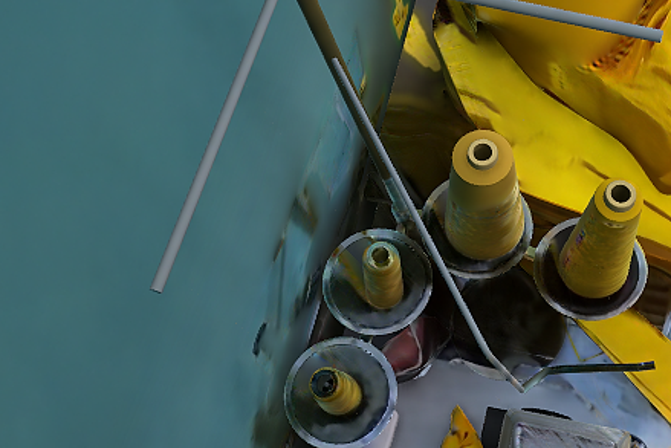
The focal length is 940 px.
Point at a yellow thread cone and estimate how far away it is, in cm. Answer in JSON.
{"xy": [599, 240], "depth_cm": 87.5}
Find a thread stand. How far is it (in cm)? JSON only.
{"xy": [413, 266], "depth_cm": 104.7}
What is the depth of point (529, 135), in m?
1.079
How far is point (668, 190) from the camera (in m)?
1.033
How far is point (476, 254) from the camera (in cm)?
99.8
